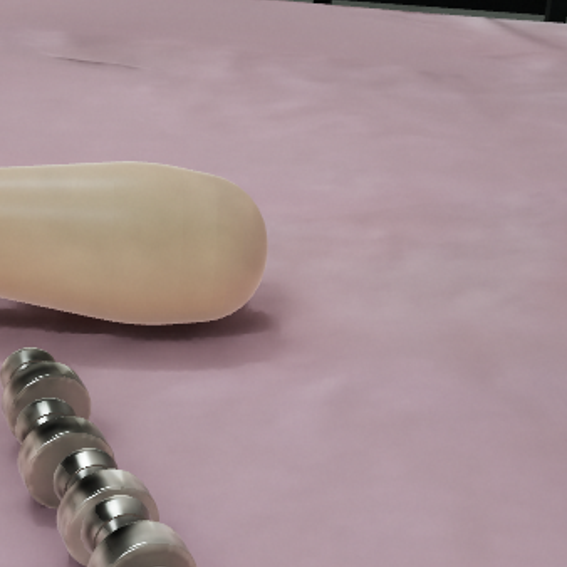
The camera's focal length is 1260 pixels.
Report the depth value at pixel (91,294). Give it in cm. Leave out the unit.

22.8

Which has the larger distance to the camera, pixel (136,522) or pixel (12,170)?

pixel (12,170)

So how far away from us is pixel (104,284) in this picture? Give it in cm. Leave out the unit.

22.6

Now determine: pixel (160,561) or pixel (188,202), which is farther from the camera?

pixel (188,202)

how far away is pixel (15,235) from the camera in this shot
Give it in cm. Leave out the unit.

22.4

